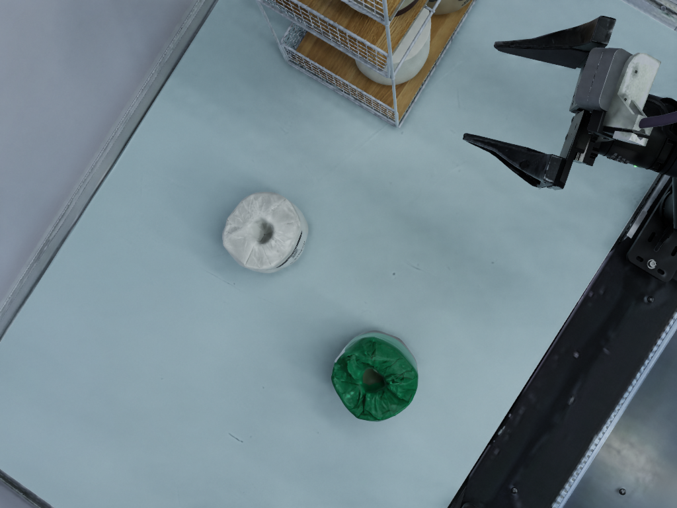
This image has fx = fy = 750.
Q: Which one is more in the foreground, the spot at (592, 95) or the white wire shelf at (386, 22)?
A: spot at (592, 95)
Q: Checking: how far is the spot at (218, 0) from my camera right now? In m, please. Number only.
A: 1.164
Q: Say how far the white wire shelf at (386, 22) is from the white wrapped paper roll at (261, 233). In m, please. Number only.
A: 0.415
